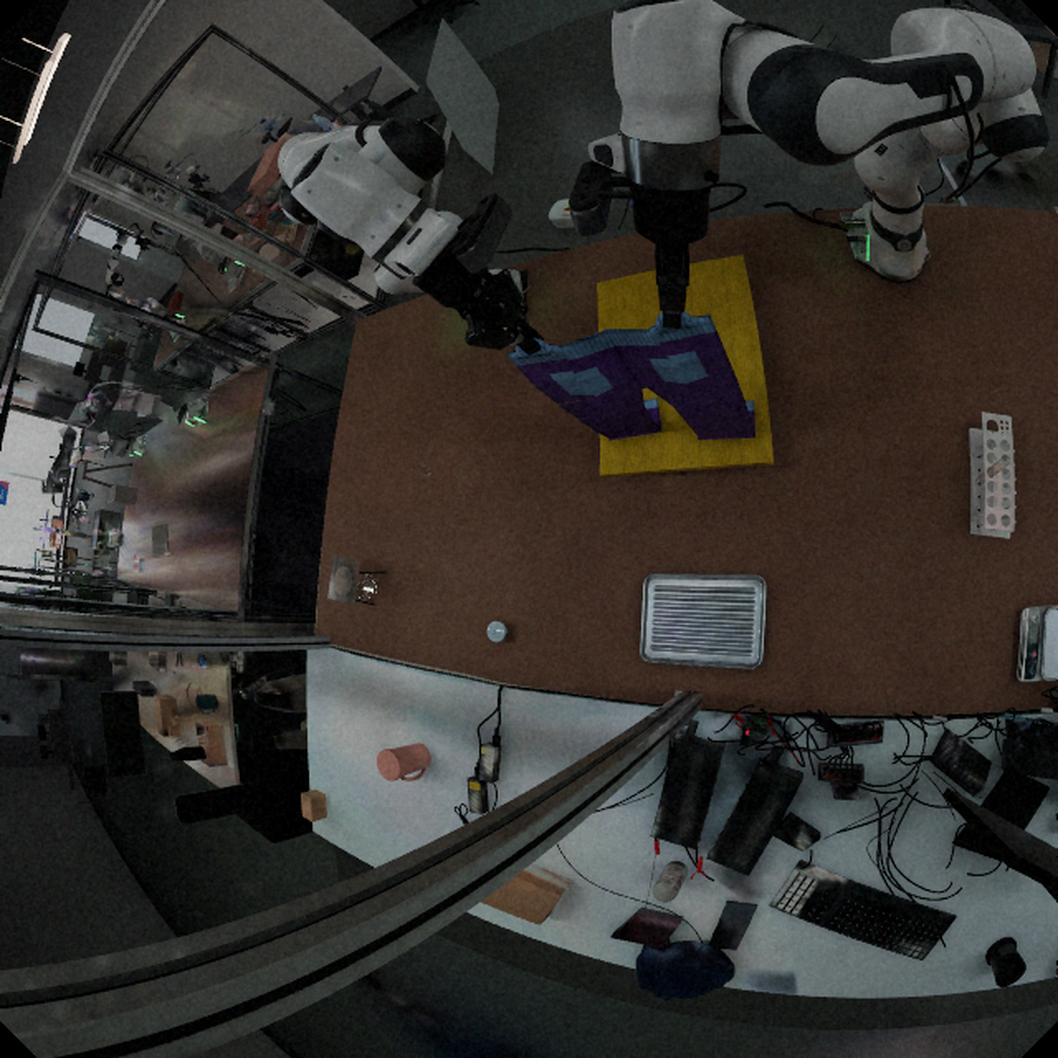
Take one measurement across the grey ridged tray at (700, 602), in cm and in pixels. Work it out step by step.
Actual span ≈ 18.8 cm
Edge pixels: (701, 666), (705, 573)
Apparent span = √((705 - 701)² + (666 - 573)²) = 93 px
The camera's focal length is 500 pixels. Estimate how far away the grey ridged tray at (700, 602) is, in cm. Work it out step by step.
Depth = focal length × actual span / apparent span = 500 × 18.8 / 93 = 101.1 cm
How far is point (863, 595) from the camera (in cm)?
80.1
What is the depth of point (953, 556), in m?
0.71
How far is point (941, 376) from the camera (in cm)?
74.9
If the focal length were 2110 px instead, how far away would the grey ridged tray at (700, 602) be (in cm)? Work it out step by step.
Depth = focal length × actual span / apparent span = 2110 × 18.8 / 93 = 426.5 cm
